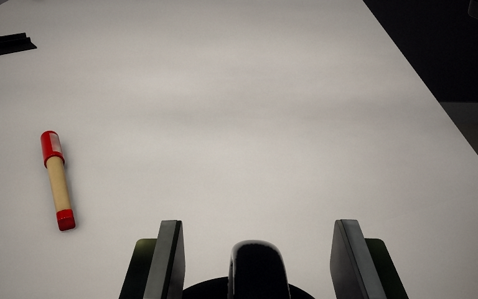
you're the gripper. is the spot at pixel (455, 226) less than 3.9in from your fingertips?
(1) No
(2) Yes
1

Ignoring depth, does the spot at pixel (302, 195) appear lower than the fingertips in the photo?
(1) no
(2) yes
1

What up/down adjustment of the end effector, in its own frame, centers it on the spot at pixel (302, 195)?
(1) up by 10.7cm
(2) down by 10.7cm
2

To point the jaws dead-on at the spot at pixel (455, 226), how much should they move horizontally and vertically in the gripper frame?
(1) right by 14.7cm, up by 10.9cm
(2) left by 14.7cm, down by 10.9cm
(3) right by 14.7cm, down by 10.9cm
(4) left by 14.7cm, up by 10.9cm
3

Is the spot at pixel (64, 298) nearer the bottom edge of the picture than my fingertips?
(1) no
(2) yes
2

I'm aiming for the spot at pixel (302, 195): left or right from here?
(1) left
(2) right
2

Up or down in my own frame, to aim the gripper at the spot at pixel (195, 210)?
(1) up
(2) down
2

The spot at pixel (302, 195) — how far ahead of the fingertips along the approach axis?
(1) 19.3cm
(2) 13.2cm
1

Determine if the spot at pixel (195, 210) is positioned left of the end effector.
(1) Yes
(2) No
1

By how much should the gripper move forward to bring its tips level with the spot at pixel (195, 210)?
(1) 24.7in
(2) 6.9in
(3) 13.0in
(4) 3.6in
2

